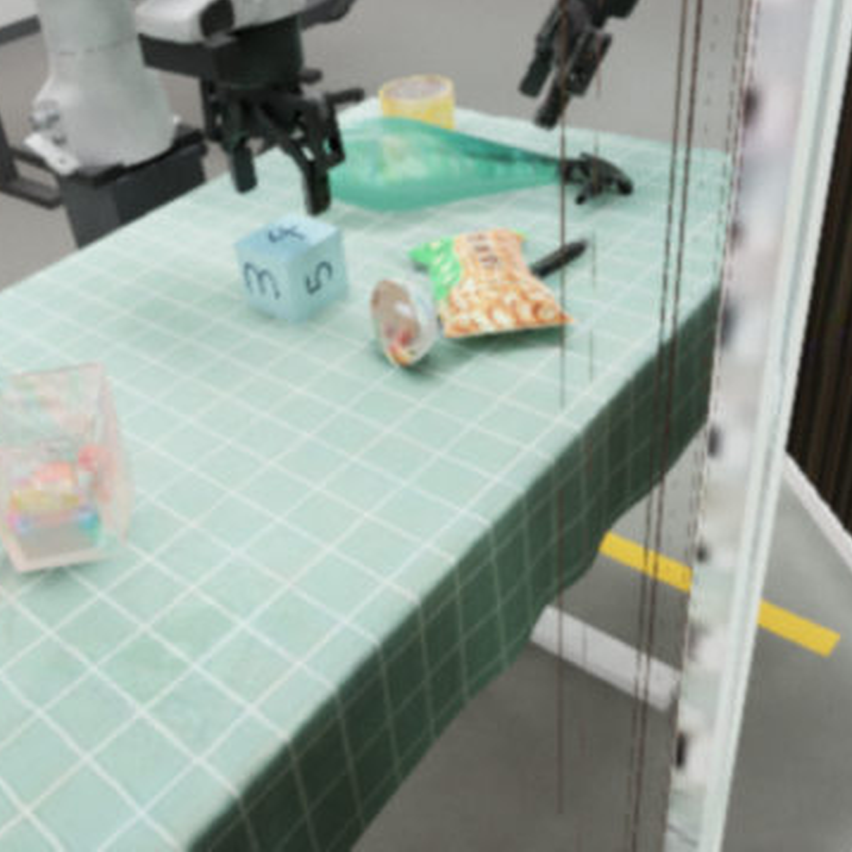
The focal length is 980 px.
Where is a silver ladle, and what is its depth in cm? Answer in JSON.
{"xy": [401, 303], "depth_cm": 81.3}
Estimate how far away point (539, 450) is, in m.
0.697
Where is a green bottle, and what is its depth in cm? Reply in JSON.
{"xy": [412, 153], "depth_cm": 97.4}
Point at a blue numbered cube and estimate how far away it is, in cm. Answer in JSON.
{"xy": [301, 279], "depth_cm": 86.2}
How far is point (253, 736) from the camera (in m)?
0.533
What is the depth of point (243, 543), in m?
0.657
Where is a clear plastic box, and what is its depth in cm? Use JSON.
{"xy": [36, 470], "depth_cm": 61.0}
